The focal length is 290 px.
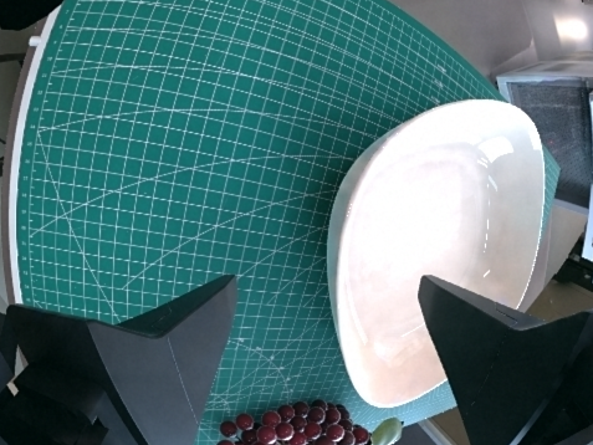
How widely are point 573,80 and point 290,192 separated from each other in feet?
4.774

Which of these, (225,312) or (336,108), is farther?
(336,108)

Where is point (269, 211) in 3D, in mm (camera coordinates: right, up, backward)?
(-17, 7, -180)

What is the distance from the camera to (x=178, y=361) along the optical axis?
0.062m

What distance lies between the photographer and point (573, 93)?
2.750 feet

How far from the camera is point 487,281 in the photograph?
10.41 inches

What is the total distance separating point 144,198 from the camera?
0.150 m

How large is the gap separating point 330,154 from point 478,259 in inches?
8.09

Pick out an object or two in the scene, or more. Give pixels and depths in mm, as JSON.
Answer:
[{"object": "red grapes", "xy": [310, 434], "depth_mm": 204}]

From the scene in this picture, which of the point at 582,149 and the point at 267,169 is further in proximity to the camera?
the point at 582,149

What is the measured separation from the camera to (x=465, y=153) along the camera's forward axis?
22.1cm

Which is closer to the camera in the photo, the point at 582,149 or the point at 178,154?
the point at 178,154

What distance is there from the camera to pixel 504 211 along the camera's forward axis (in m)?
0.242

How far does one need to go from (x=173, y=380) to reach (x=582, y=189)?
5.955 ft

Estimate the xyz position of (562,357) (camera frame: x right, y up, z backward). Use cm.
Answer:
(5.4, -2.6, -3.7)

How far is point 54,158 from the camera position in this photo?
0.122 meters

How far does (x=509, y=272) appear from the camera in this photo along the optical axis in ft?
0.821

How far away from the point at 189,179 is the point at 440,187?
19.0cm
